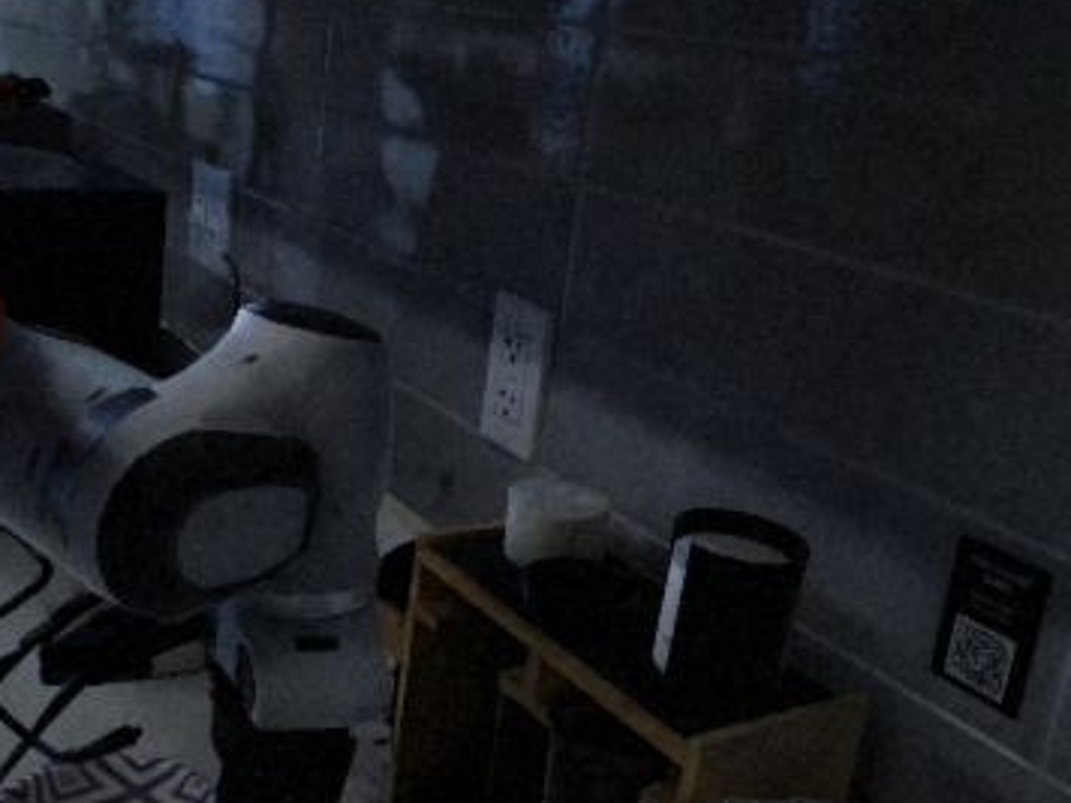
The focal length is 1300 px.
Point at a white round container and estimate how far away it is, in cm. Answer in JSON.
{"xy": [555, 503], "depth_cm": 77.8}
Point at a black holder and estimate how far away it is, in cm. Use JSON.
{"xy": [714, 566], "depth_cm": 62.3}
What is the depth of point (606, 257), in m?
0.859
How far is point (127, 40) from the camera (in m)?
1.675
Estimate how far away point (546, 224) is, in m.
0.915
